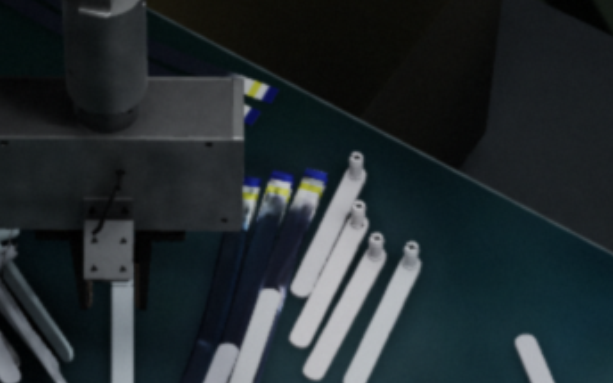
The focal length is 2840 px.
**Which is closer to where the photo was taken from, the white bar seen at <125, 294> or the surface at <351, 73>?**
white bar seen at <125, 294>

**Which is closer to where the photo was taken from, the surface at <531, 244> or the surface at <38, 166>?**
surface at <38, 166>

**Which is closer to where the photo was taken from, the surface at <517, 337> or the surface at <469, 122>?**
surface at <517, 337>

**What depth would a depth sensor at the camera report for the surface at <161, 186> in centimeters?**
156

